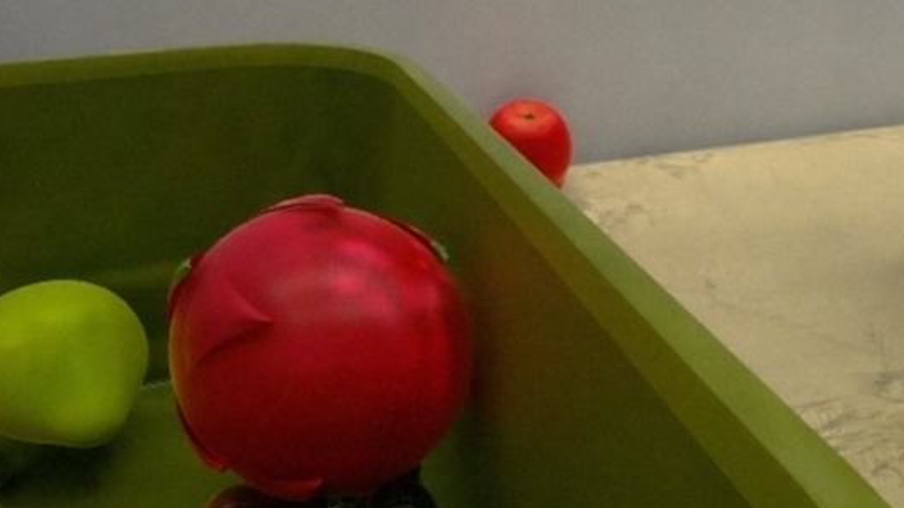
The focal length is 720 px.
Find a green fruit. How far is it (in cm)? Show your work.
Pixel: (41, 355)
Edge pixels: (39, 443), (58, 280)
Size in pixels = sqrt((58 - 39)**2 + (443 - 280)**2) = 164 px
Physical size ~ 6.5 cm
Depth = focal length * physical size / size in pixels = 720 * 6.5 / 164 = 28.5 cm
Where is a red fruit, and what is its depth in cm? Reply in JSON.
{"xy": [322, 355], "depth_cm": 16.8}
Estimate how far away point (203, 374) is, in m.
0.180
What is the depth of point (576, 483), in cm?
14.8
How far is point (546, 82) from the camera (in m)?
0.622
